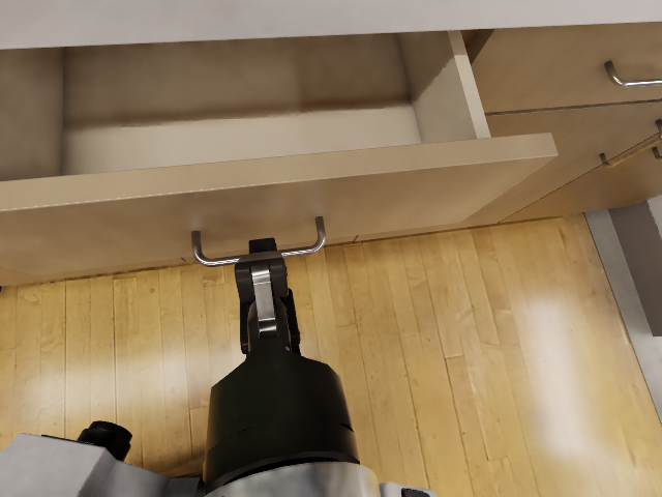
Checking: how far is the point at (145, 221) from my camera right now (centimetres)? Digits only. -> 25.5
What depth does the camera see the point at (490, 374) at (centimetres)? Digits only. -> 103.0
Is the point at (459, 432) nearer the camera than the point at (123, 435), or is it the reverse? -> point at (123, 435)
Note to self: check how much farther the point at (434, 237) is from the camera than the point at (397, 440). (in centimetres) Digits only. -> 15.3
